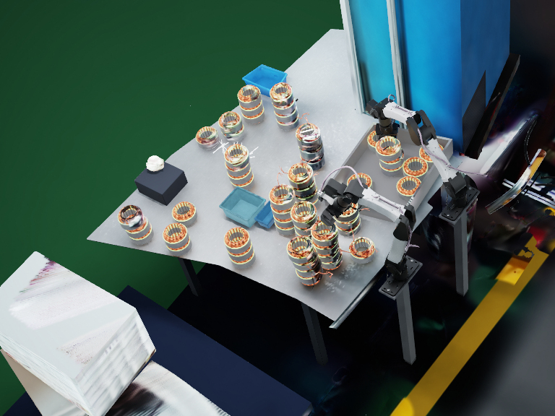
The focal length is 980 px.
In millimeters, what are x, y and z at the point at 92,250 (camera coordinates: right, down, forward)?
(-1029, 235, 5430)

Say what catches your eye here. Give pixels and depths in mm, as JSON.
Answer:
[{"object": "blue bin", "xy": [236, 209], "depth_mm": 4523}, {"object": "white box", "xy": [45, 336], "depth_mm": 3814}, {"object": "stator", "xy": [173, 241], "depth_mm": 4332}]

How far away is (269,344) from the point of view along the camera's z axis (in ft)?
15.978

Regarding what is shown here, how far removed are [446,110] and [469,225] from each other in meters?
0.713

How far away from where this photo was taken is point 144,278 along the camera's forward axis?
5.250m

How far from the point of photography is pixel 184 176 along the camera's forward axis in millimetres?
4635

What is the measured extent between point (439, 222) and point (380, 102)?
709mm

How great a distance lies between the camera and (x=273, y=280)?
425.1 centimetres

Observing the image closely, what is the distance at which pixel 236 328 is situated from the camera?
4959 mm

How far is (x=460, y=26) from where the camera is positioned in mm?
3892

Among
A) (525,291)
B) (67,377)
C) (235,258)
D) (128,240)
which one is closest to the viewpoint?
(67,377)

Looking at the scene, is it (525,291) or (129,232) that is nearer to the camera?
(129,232)

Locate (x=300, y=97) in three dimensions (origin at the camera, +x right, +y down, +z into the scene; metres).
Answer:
(0.118, -0.553, 4.905)

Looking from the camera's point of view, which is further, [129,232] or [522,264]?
[522,264]

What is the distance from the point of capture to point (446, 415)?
14.714 feet

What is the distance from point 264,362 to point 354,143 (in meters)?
1.163

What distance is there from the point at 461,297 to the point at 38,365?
210.6 cm

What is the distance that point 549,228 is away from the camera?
5020mm
